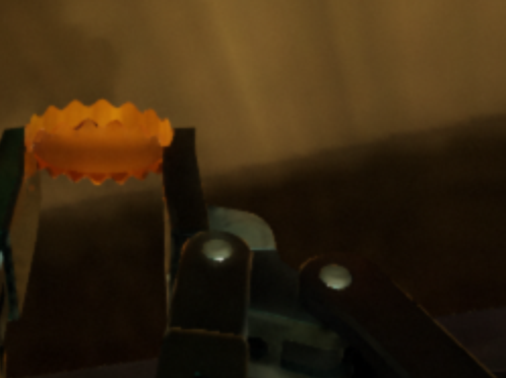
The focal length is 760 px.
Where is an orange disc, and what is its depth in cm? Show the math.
Pixel: (92, 129)
Edge pixels: (24, 142), (170, 142)
Size in the image = 170 - 24 = 146 px
Physical size: about 3.0 cm
Depth = focal length * physical size / size in the image = 760 * 3.0 / 146 = 15.6 cm
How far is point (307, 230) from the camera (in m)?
0.328
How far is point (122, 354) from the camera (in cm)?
42.5
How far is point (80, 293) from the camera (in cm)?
37.0
